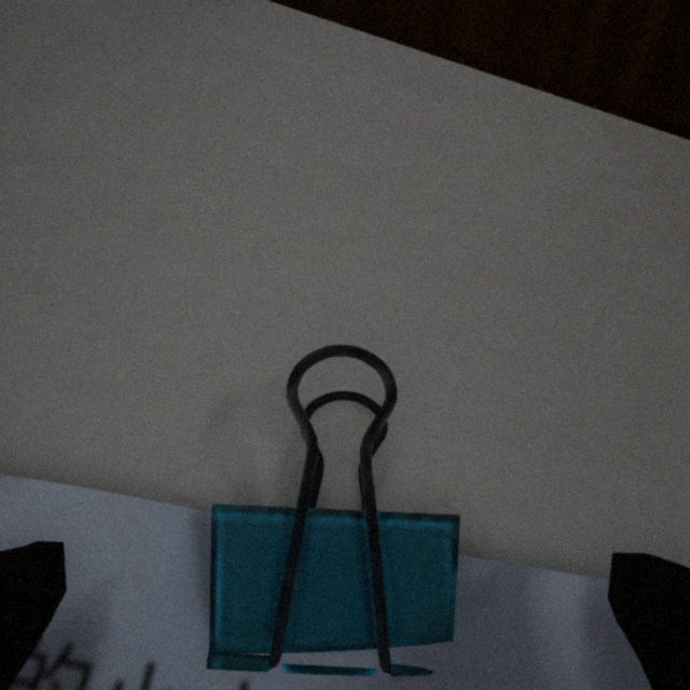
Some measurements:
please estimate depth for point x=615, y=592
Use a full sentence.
From the look of it, point x=615, y=592 is 0.120 metres from the camera.
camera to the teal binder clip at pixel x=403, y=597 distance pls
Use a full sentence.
The camera sees the teal binder clip at pixel x=403, y=597 at a depth of 0.140 metres.
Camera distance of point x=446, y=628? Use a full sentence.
From the look of it, point x=446, y=628 is 0.140 metres from the camera.
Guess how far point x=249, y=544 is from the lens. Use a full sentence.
Relative to the camera, point x=249, y=544 sits at a depth of 0.140 metres.
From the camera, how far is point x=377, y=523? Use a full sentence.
The distance between the lens and point x=377, y=523 is 0.137 metres.
